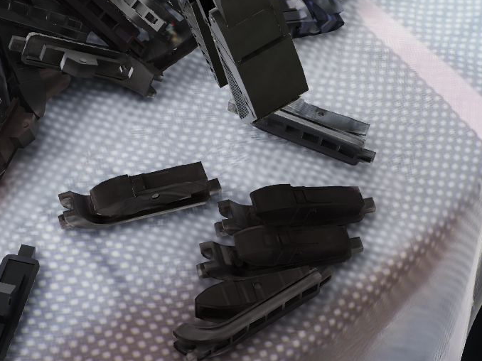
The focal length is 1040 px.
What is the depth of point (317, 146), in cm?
51.5
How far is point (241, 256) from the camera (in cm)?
45.6
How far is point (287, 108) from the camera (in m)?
0.517
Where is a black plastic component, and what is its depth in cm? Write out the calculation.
Position in the image: (187, 178)
Edge pixels: (92, 203), (206, 174)
Apparent size = √((206 − 92)² + (203 − 174)²) = 118 px
Real size ≈ 5.4 cm
Distance = focal length × real size / apparent size = 1040 × 5.4 / 118 = 47.6 cm
